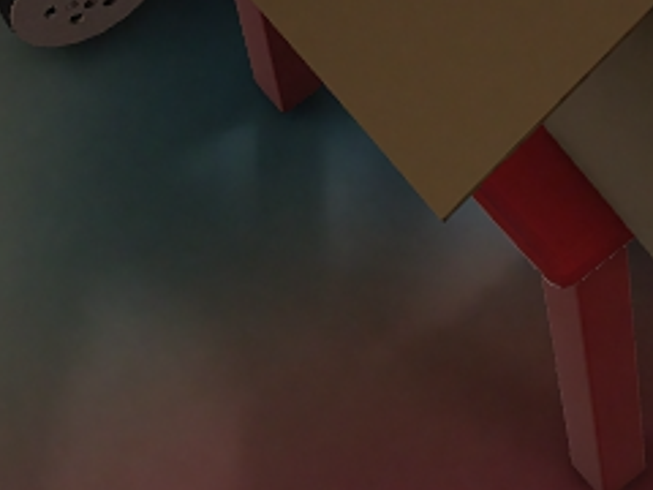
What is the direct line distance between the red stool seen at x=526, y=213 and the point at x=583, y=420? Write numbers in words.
thirty-two centimetres
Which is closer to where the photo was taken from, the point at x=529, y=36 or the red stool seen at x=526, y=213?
the point at x=529, y=36
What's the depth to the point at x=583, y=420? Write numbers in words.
one hundred eighty-four centimetres
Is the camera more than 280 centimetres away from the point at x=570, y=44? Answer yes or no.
no
